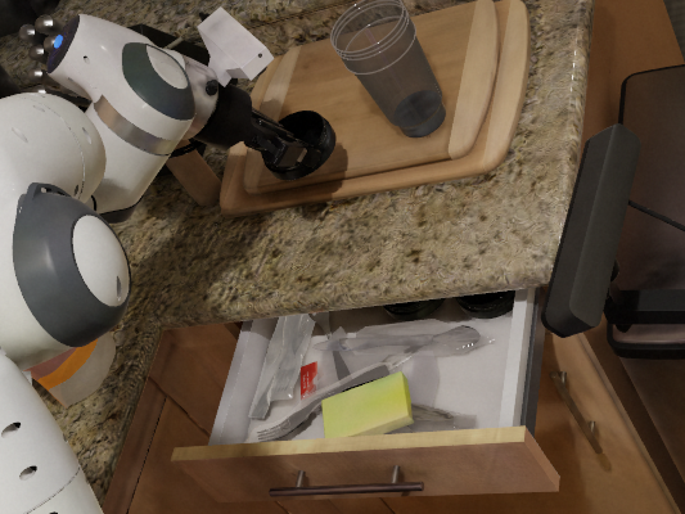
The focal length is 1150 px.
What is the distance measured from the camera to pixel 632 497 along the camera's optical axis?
1.755 metres

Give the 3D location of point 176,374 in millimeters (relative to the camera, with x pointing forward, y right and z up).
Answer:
(1644, -237, -168)

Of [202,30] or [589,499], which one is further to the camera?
[589,499]

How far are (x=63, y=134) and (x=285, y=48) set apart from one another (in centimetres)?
90.5

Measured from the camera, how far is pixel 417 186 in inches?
58.41

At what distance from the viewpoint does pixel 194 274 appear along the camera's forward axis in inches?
62.12

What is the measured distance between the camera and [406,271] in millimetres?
1398

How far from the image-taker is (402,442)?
129.7 centimetres

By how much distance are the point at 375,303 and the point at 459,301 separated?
120mm

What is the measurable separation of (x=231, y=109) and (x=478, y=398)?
453 millimetres

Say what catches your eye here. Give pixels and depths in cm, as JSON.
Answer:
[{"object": "yellow sponge", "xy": [392, 409], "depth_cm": 140.4}, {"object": "plastic fork", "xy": [288, 425], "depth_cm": 147.2}, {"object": "clear plastic cup", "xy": [419, 108], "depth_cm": 143.9}]

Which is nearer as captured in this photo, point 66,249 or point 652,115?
point 66,249

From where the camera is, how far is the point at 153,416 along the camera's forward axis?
158.6cm

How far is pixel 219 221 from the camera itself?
5.334 feet

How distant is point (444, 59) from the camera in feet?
5.138

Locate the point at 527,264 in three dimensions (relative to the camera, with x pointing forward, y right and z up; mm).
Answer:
(1319, 211, -8)

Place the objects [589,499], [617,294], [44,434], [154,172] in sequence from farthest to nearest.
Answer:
[589,499] → [154,172] → [617,294] → [44,434]

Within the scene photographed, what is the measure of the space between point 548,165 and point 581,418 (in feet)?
1.194
